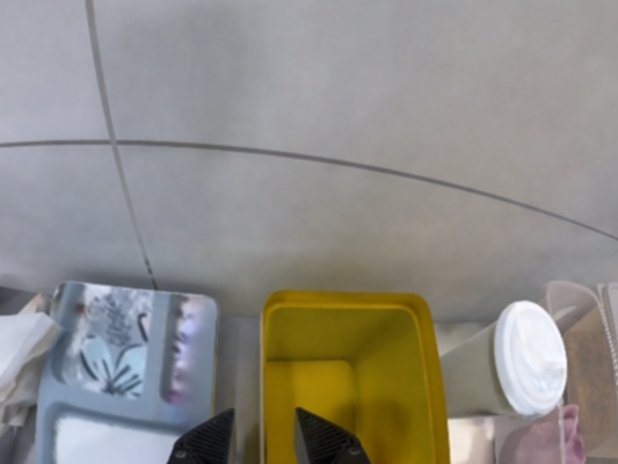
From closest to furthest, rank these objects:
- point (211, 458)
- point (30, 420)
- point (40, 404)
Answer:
1. point (211, 458)
2. point (40, 404)
3. point (30, 420)

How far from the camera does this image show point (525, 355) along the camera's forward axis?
0.170 metres

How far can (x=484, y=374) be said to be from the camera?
0.594ft

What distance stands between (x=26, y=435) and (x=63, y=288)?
0.469ft

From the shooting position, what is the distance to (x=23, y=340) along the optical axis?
0.127 meters

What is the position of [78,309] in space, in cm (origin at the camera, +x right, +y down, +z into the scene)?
(-16.3, 5.4, 17.9)

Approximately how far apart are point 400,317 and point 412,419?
0.073 m

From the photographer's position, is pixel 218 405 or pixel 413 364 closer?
pixel 413 364

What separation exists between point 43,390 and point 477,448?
39.6 cm

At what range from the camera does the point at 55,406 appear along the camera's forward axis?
139mm

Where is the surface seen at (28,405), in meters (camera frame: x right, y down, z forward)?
(-0.226, 0.143, 0.158)

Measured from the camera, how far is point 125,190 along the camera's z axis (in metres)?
0.136

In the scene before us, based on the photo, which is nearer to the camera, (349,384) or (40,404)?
(40,404)

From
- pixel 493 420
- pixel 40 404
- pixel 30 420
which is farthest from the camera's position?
pixel 493 420

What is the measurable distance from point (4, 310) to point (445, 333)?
1.513 ft

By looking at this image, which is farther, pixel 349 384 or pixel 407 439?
pixel 349 384

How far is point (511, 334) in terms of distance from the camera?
0.577 ft

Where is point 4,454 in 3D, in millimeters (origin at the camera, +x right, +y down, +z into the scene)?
(-237, 180, 121)

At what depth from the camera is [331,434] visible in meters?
0.127

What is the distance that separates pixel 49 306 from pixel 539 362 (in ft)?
1.271

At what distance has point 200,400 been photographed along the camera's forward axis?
0.585ft

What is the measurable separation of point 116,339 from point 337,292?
0.152m

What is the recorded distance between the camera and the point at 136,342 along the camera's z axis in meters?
0.183
